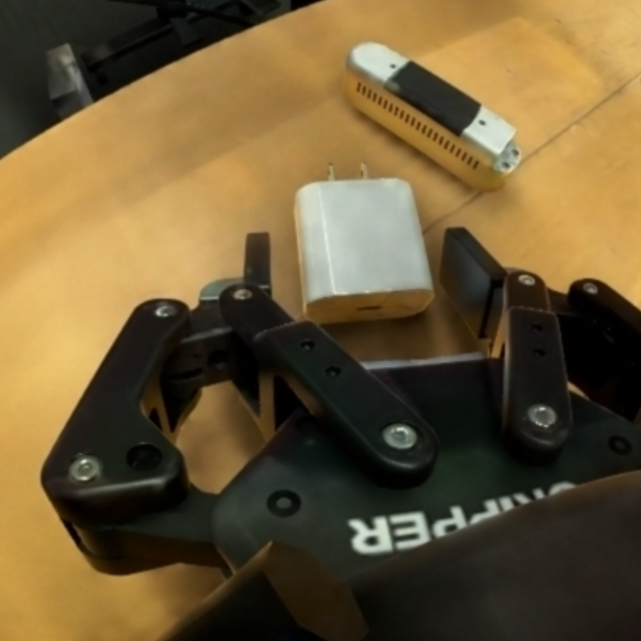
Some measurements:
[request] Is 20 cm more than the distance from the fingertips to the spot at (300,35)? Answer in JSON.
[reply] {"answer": true}
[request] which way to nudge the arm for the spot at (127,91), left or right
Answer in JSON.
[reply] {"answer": "left"}
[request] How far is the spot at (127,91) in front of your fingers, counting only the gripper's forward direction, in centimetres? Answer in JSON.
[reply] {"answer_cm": 9}
